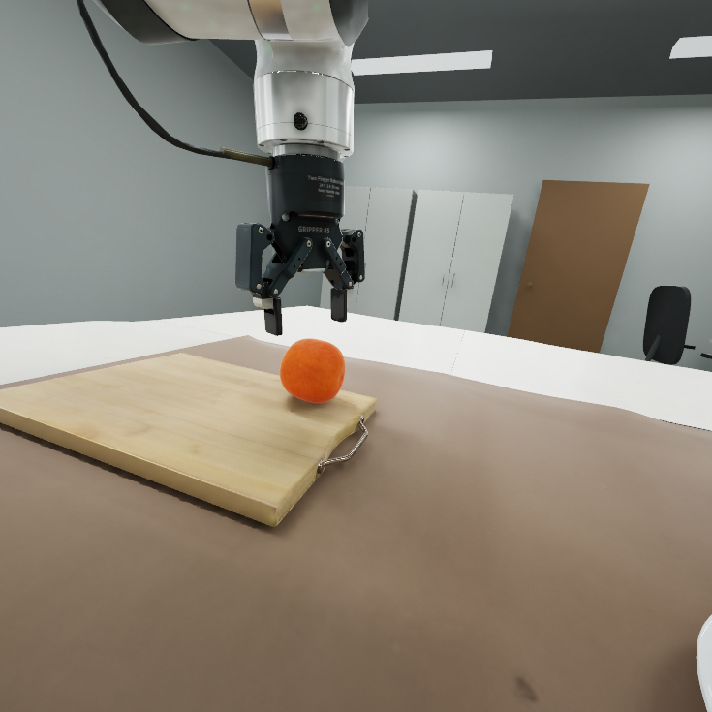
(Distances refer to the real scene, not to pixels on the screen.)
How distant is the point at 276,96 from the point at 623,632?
42.5 cm

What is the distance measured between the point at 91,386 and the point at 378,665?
38.1 centimetres

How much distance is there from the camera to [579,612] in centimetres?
19.1

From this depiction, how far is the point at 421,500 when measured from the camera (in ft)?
0.90

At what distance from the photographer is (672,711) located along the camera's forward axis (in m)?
0.15

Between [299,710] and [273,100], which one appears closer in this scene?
[299,710]

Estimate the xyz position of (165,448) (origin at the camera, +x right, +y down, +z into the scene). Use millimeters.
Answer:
(-151, 73, 274)

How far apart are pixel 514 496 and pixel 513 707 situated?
0.17m

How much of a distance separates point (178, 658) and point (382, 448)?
229 mm

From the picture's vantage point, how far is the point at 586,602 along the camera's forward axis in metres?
0.20

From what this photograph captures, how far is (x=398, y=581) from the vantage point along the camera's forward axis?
19.7 centimetres

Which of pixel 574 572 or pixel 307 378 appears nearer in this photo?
pixel 574 572

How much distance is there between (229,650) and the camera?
6.02 inches

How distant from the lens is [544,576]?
212 mm

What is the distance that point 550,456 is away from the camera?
375 millimetres

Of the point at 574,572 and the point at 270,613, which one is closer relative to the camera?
the point at 270,613

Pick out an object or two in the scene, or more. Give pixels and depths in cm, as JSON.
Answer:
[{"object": "light wooden cutting board", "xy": [270, 460], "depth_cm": 27.4}, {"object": "orange", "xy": [310, 359], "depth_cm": 36.4}]

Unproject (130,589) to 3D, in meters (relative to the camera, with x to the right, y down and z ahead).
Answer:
(-0.115, 0.119, 0.175)
